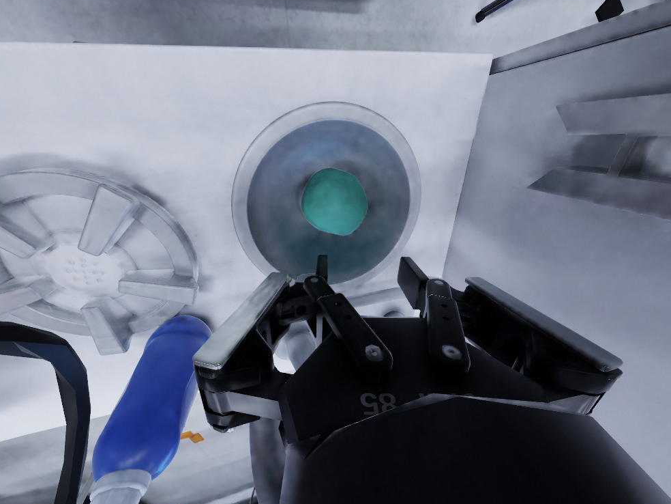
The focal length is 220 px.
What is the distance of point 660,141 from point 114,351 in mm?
349

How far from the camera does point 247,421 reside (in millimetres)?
77

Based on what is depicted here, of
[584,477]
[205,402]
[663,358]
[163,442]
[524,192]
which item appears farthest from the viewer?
[524,192]

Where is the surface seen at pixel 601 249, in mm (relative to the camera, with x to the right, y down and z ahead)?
(147, -2, 126)

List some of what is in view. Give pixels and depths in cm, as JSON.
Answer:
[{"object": "blue detergent bottle", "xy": [161, 377], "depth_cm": 15.2}, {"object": "green ball", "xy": [345, 201], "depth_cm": 19.7}, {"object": "white panel", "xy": [596, 34], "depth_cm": 11.9}]

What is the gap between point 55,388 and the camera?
206 mm

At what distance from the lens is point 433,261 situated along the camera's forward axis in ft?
0.813

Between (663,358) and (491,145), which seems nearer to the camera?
(663,358)

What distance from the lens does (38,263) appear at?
147 millimetres

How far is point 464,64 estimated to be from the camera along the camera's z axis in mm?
165

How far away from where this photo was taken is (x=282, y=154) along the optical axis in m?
0.194

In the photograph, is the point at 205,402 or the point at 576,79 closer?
the point at 205,402

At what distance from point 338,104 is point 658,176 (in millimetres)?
167

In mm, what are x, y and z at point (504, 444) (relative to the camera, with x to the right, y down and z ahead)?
(24, 27, 32)

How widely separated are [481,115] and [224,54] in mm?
192

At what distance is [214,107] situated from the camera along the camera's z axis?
0.464ft

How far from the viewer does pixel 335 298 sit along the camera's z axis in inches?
3.87

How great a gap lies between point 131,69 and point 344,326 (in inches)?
7.11
